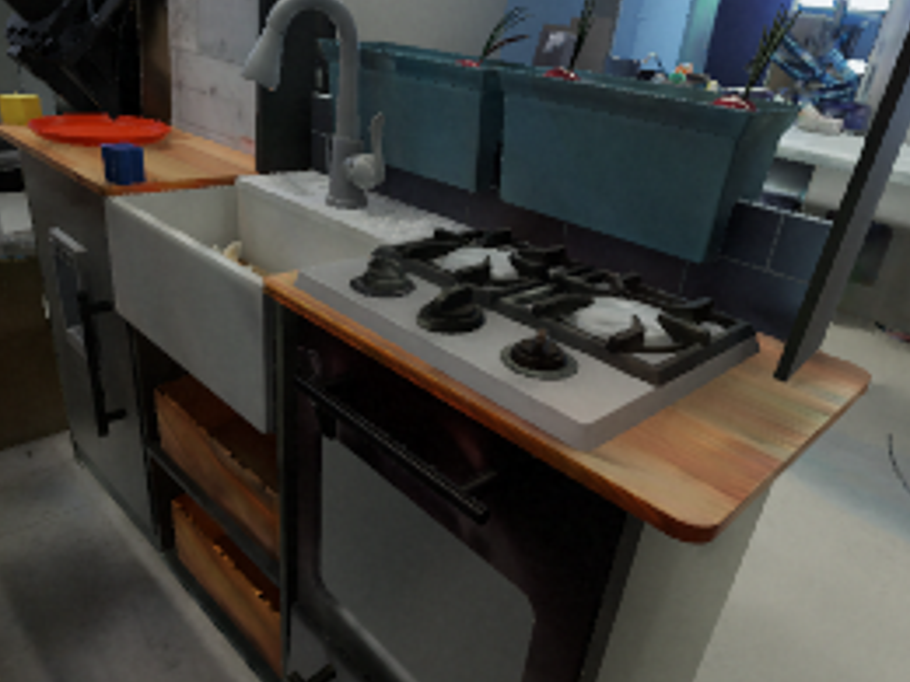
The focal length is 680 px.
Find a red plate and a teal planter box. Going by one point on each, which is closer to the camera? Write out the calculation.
Red plate: pixel (71, 127), depth ≈ 100.7 cm
Teal planter box: pixel (684, 148), depth ≈ 52.6 cm
Depths: 52.6 < 100.7
Answer: teal planter box
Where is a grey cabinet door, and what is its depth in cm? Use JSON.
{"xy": [117, 435], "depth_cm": 101.2}
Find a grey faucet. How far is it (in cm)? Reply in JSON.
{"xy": [274, 29], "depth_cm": 67.0}
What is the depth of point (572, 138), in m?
0.595
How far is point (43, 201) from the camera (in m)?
0.961
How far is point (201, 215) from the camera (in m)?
0.853
